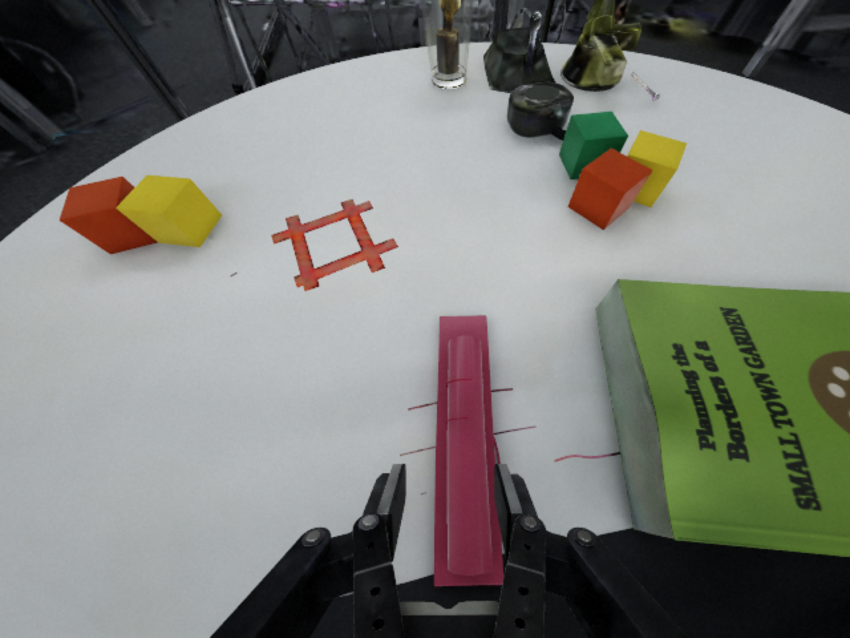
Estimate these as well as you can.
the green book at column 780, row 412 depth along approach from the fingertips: 3.1 centimeters
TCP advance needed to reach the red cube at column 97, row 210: 15.2 centimeters
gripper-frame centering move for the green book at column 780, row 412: right 20.8 centimeters, up 2.2 centimeters
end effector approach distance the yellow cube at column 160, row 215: 15.4 centimeters
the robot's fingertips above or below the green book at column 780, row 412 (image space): below
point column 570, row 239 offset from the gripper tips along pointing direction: 18.8 centimeters
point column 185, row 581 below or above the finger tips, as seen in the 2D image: below
